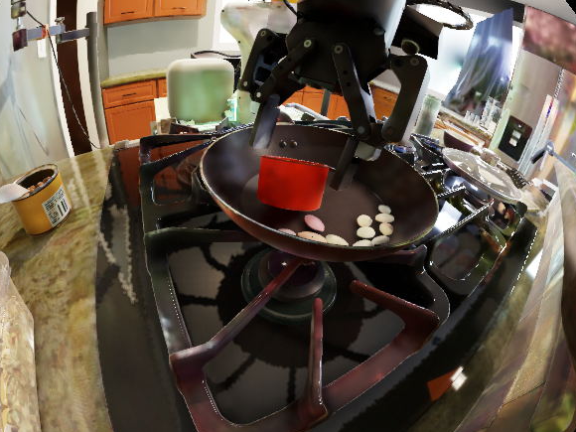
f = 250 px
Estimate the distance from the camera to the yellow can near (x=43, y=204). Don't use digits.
One hundred ninety-five millimetres
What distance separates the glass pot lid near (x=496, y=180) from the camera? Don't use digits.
Three hundred twenty-six millimetres
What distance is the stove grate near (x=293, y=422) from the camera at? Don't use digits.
One hundred three millimetres
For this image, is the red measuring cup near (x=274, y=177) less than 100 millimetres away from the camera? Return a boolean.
False
